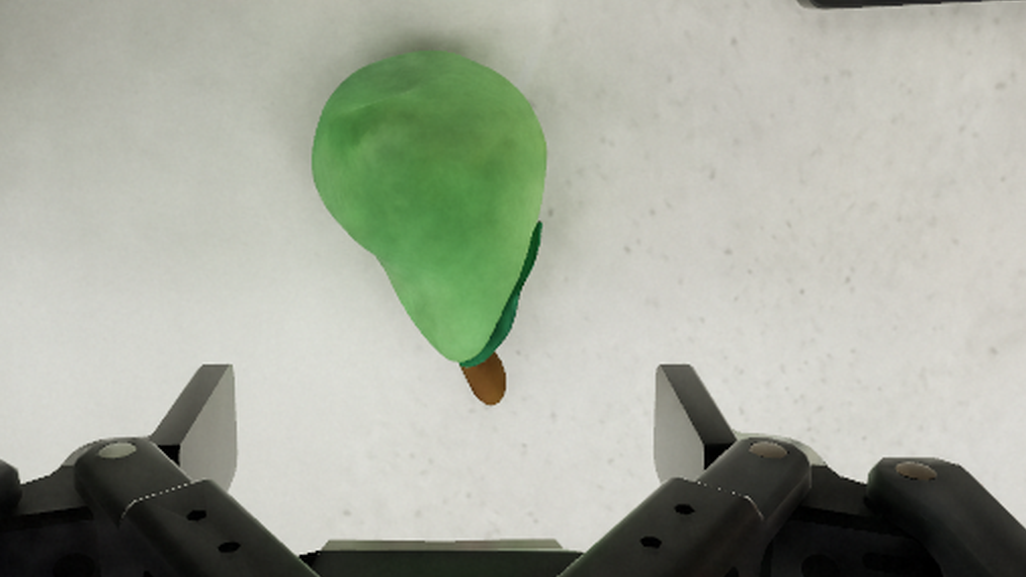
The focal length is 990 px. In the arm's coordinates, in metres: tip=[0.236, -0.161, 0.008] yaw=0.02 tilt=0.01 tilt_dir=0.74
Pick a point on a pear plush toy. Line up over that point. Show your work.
Pear plush toy: pixel (401, 142)
Going straight down, the gripper lands at: (448, 309)
Gap right in the picture ≈ -0.011 m
Gap up in the picture ≈ 0.045 m
Picture right, in the arm's axes = (cos(yaw), sin(yaw)) = (cos(0.02), sin(0.02)) = (1.000, 0.020)
Picture up, in the arm's axes = (-sin(yaw), cos(yaw)) = (-0.020, 1.000)
Move = gap right × picture right + gap up × picture up = -0.011 × (1.000, 0.020) + 0.045 × (-0.020, 1.000) = (-0.012, 0.045) m
Goal = tip + move = (0.236, -0.161) + (-0.012, 0.045) = (0.224, -0.116) m
Length of the move = √((-0.012)² + 0.045²) = 0.047 m
Lined up before moving (within 0.02 m)? 0.047 ≥ 0.02, so no
